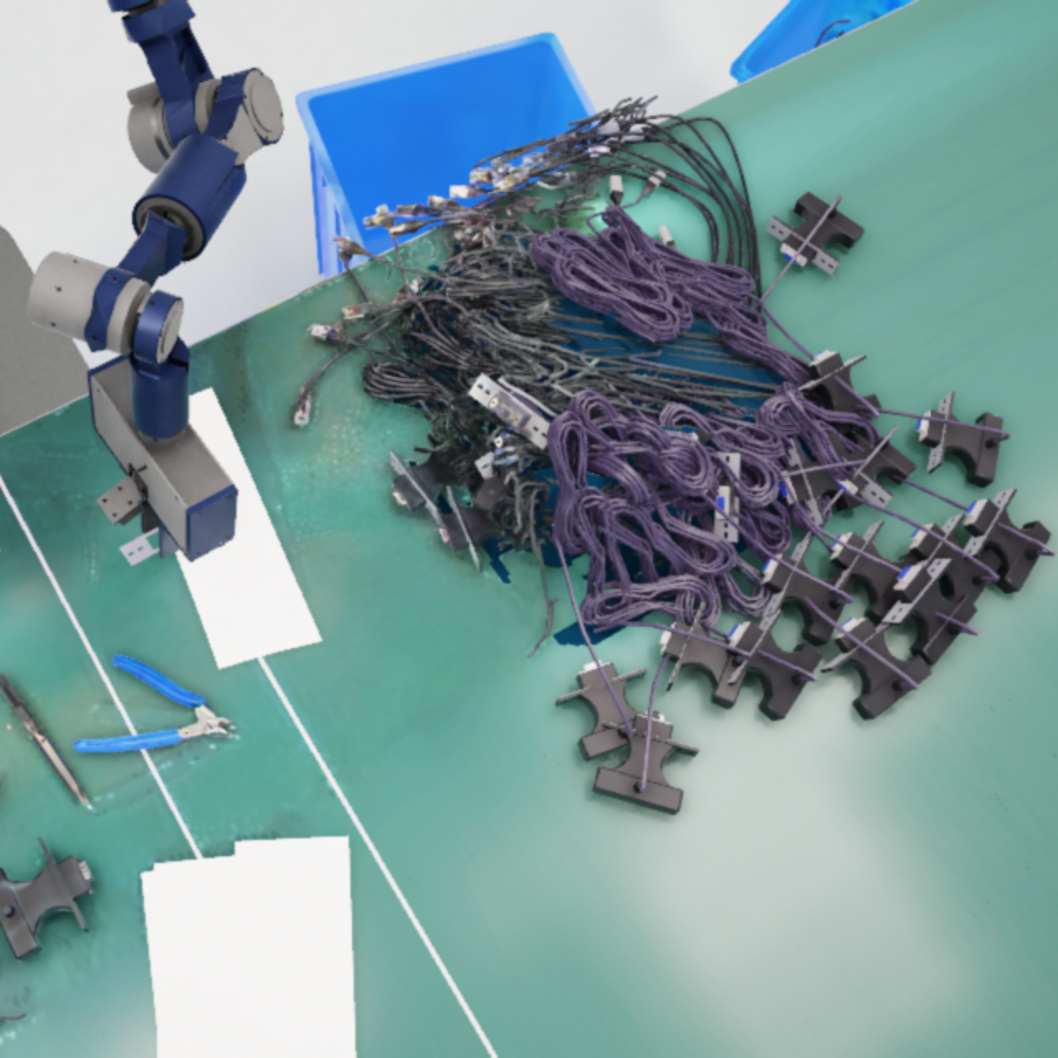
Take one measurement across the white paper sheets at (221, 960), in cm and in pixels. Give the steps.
Actual span ≈ 9.7 cm
Endpoints: (150, 970), (269, 954)
Span in the image = √((269 - 150)² + (970 - 954)²) = 120 px
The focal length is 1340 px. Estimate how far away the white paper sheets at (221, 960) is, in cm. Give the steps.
Depth = focal length × actual span / span in the image = 1340 × 9.7 / 120 = 108.3 cm
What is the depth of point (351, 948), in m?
1.10
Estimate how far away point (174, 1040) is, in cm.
106.3
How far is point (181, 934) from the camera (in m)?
1.10
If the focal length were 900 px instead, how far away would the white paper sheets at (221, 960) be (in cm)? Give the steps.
Depth = focal length × actual span / span in the image = 900 × 9.7 / 120 = 72.8 cm
